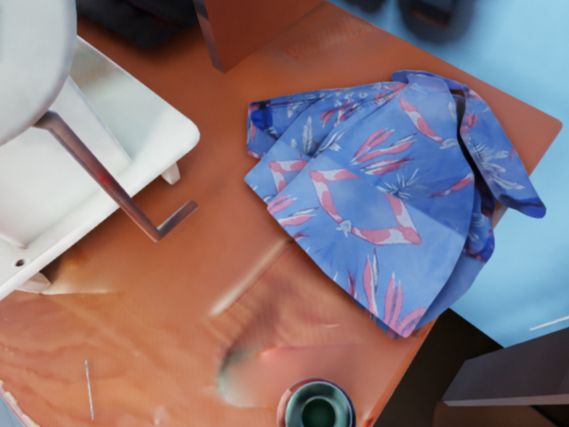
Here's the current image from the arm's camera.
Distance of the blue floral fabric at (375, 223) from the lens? 25.9 cm
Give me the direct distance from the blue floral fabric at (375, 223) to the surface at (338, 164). 6.1 cm
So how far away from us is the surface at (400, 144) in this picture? 29.4 cm
